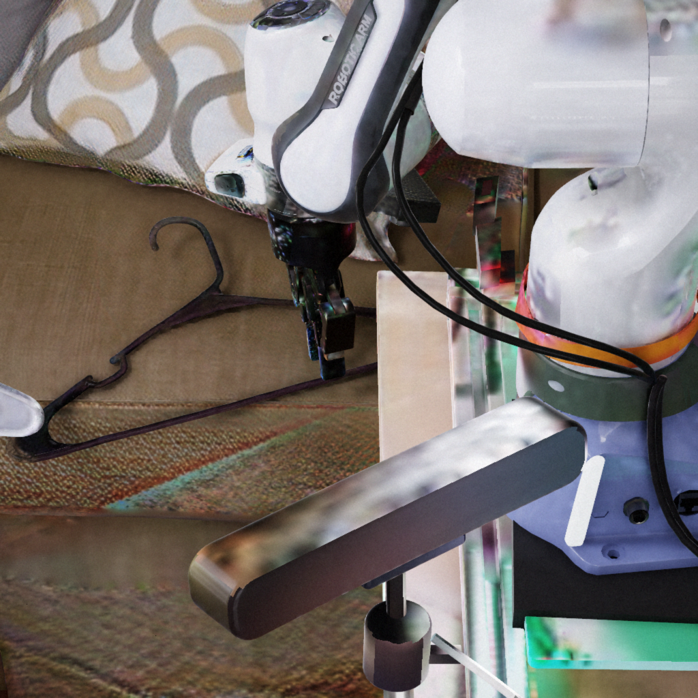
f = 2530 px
Operator: What's the distance to the dark clothes hanger near x=215, y=300 from the camera position?
Robot: Around 2.37 metres.
Operator: How far away does pixel x=482, y=123 sit from the point where this was shot?
Robot: Close to 1.50 metres.
Operator: i need the depth for pixel x=652, y=178
Robot: Roughly 1.55 metres.
